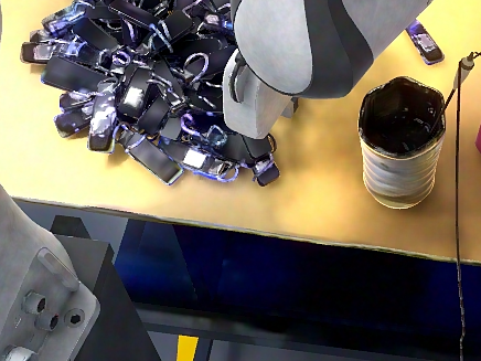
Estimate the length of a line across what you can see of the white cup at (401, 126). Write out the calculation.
Actual size ≈ 11.2 cm
Edges: (401, 76), (401, 208)
Size in the image = 208 − 76 = 132 px
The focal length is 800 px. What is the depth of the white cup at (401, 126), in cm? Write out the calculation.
Distance from the camera = focal length × actual size / size in the image = 800 × 11.2 / 132 = 67.9 cm
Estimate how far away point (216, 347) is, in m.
1.87
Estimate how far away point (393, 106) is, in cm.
68.3
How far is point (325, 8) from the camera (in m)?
0.46
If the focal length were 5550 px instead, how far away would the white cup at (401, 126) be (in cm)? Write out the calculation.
Distance from the camera = focal length × actual size / size in the image = 5550 × 11.2 / 132 = 470.9 cm
